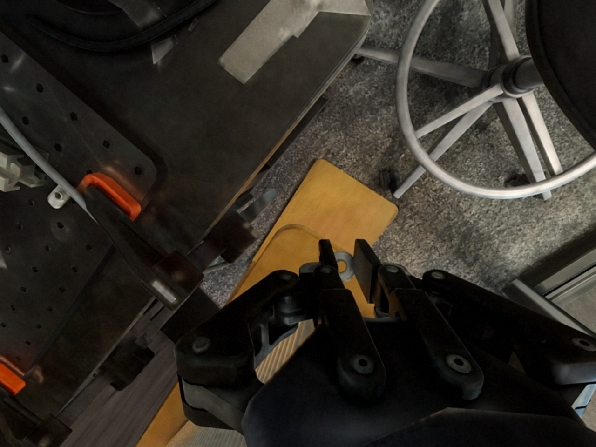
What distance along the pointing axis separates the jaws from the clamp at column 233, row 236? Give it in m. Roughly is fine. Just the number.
0.08
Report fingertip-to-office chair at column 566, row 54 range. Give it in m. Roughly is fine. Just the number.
0.18
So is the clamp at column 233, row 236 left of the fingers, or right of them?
left
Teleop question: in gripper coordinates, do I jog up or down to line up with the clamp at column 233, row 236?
down
